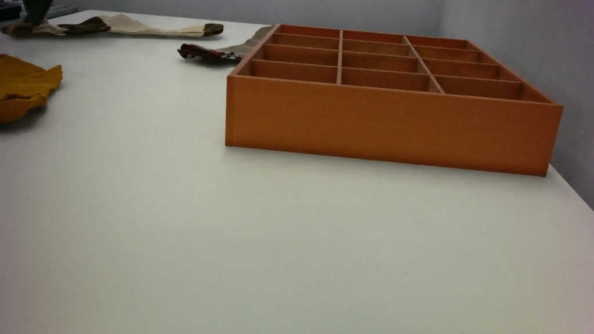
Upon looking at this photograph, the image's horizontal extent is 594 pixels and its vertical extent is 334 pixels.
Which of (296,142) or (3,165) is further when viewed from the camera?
(296,142)

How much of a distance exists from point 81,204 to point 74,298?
0.100 meters

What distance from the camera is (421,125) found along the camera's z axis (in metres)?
0.440

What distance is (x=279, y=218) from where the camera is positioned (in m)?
0.347

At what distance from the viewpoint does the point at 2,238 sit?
303 millimetres

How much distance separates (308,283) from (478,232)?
0.417 ft

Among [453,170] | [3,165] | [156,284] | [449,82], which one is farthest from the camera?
[449,82]

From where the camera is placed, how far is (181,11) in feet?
3.892

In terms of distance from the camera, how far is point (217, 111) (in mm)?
552

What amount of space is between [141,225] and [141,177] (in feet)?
0.234

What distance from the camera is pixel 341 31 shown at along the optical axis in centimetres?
73.6

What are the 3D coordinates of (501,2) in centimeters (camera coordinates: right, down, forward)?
(26.3, -21.2, 72.4)

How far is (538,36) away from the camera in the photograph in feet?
1.897

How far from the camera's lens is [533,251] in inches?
13.07

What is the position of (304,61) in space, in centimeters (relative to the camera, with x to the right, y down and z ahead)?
(0.8, -11.2, 59.8)

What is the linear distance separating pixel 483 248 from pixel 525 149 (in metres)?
0.143

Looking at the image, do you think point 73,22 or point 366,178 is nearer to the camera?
point 366,178
